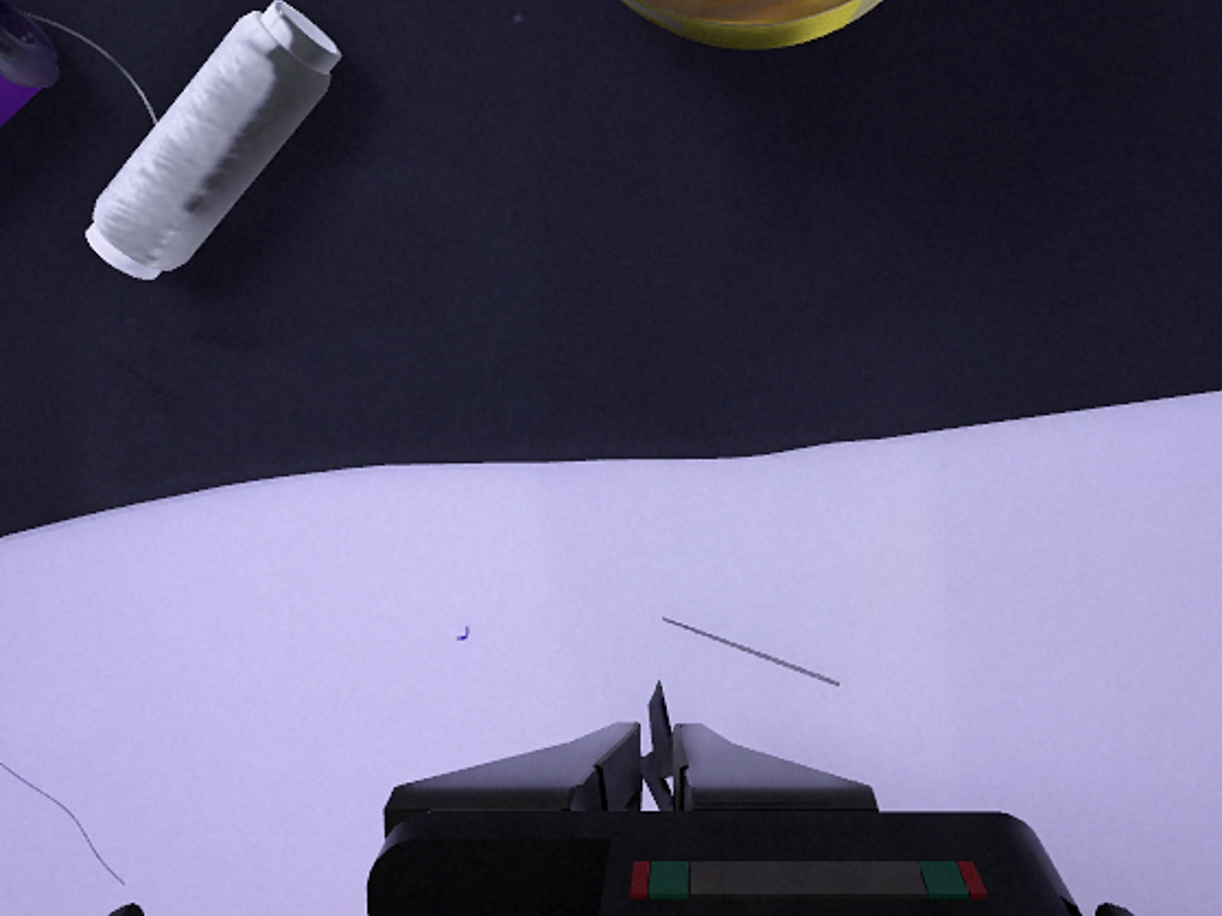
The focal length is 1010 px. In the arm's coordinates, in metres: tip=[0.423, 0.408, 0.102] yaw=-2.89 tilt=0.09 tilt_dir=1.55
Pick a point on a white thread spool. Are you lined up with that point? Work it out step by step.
White thread spool: pixel (197, 169)
Spot straight below the gripper: (671, 652)
Offset right in the image: about -0.085 m
Offset up in the image: about 0.106 m
Image right, in the arm's axes = (cos(yaw), sin(yaw)) = (cos(-2.89), sin(-2.89)) = (-0.969, -0.249)
Image up, in the arm's axes = (-sin(yaw), cos(yaw)) = (0.249, -0.969)
Move = offset right * image right + offset up * image up = -0.085 * (-0.969, -0.249) + 0.106 * (0.249, -0.969) = (0.109, -0.082) m
Target = tip + move = (0.423, 0.408) + (0.109, -0.082) = (0.532, 0.326) m
Length of the move = sqrt(0.109^2 + (-0.082)^2) = 0.136 m
Lined up (within 0.02 m)? 0.136 >= 0.02, so no
